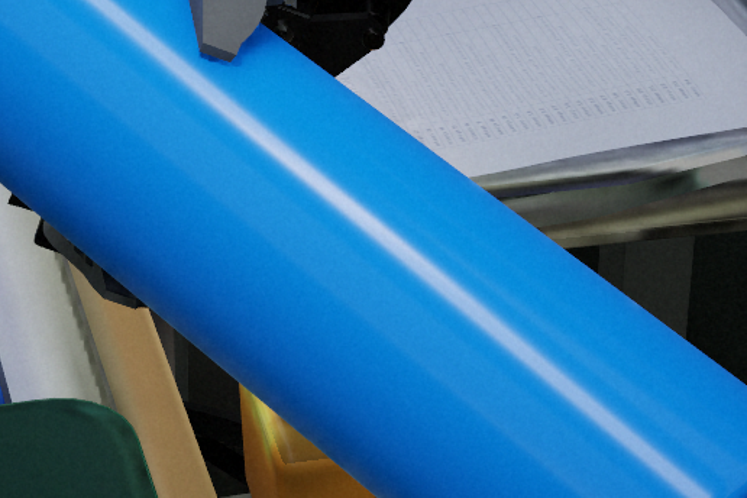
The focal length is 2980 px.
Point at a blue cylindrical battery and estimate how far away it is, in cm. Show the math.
Pixel: (368, 281)
Edges: (232, 376), (411, 136)
Apparent size = √((411 - 232)² + (376 - 136)²) = 299 px
True size ≈ 3.9 cm
Distance from the camera = focal length · true size / apparent size = 2980 · 3.9 / 299 = 38.9 cm
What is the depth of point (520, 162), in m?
1.066
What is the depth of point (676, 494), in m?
0.348
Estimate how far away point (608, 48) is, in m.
1.136
